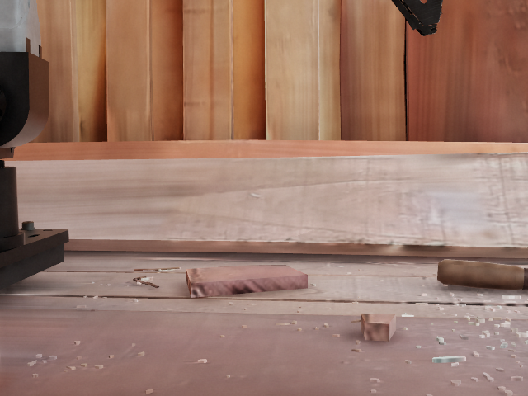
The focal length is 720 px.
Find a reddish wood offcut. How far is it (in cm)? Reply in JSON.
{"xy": [233, 275], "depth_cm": 57.4}
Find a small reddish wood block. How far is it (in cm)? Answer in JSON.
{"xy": [382, 322], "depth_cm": 40.9}
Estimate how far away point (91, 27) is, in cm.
85.9
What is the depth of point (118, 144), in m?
0.84
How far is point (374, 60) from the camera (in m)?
0.81
